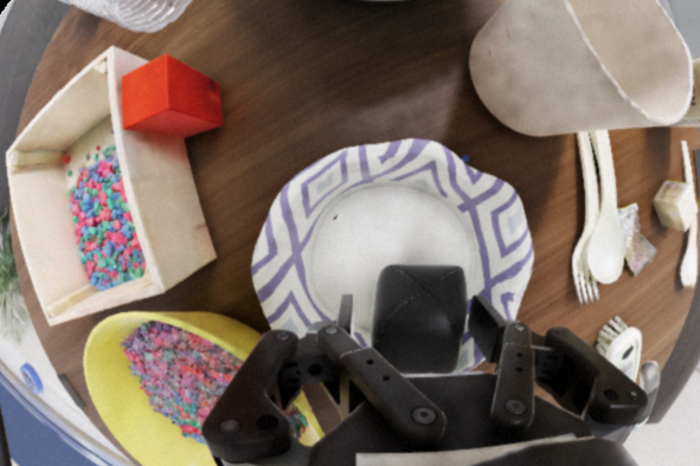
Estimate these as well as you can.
> Check the distance from my fingertips to the plastic utensil located at (592, 207). Roughly is fine. Reply in plain English.
Distance from the fingertips to the plastic utensil located at (592, 207): 0.14 meters.
> Relative to my fingertips, how far to the side is the gravel located at (106, 215)? Roughly is fine. Use a full sentence.
I need to move sideways to line up with the gravel located at (106, 215), and the move is 0.21 meters to the left.
> What's the move from fingertips to the wooden box located at (91, 121), per gripper axis? Roughly is fine. Use a full sentence.
Along the gripper's own axes, the wooden box located at (91, 121) is offset from the fingertips by 0.22 meters to the left, 0.13 meters up and 0.01 meters forward.
> Does pointing the jaws straight at the gravel located at (106, 215) require an upward or a downward shift in the gripper camera image? Use a full sentence.
In the wrist camera image, pointing straight at the gravel located at (106, 215) requires the gripper to move up.
> pointing at point (214, 64): required horizontal and vertical move
Roughly is fine. Use a full sentence.
Before approaching point (214, 64), the arm must first move 0.12 meters to the left and 0.15 meters up.
> Q: fingertip offset to point (248, 323) in gripper frame? Roughly is fine. Use a full sentence.
Reaching point (248, 323) means the fingers travel 0.11 meters to the left, 0.02 meters down and 0.02 meters forward.
> What's the depth of the gravel located at (106, 215) in this frame? Roughly is fine. Use a full sentence.
The estimated depth of the gravel located at (106, 215) from the camera is 0.16 meters.
> left/right distance from the fingertips to point (440, 4)
Roughly is fine. Use a full sentence.
Taken left-right from the claw, point (440, 4) is located 0.02 meters to the right.
